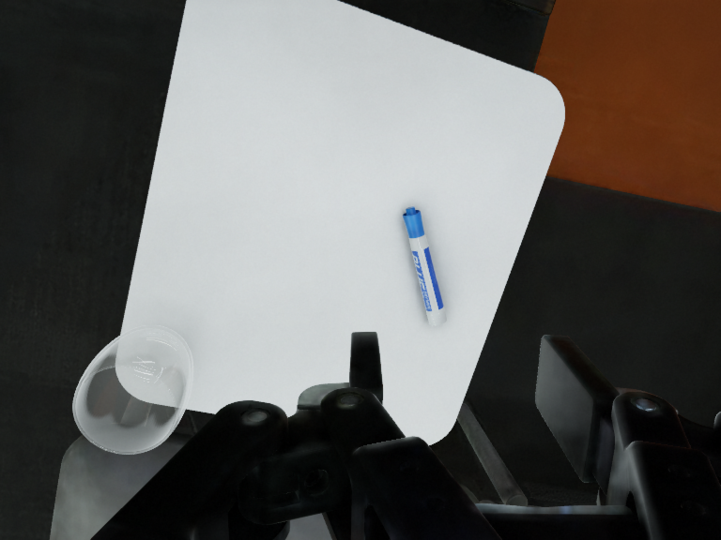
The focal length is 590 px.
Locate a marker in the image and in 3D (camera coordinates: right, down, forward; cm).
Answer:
[432,294], at (7.0, 2.4, 57.4)

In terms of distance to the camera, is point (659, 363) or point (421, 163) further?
point (659, 363)

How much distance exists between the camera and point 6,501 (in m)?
1.307

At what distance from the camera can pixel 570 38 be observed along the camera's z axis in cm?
114.5

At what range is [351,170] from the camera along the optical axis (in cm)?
55.0

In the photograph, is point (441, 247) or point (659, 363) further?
point (659, 363)

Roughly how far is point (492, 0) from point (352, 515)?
1178mm

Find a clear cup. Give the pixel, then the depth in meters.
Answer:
(151, 397), 0.563 meters

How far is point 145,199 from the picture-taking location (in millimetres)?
1152

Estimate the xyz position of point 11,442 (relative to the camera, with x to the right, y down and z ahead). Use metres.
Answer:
(-0.751, 0.373, 1.269)

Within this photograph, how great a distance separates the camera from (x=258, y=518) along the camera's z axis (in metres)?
0.114

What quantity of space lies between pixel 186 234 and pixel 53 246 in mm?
751

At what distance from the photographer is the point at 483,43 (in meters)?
1.132

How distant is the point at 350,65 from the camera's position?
0.524m

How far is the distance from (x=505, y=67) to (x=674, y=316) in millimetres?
1036

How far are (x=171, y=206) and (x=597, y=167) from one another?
3.168 ft

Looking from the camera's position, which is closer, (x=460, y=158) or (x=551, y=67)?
(x=460, y=158)

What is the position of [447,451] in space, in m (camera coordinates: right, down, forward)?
(0.204, 0.427, 1.385)

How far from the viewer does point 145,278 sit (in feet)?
1.838
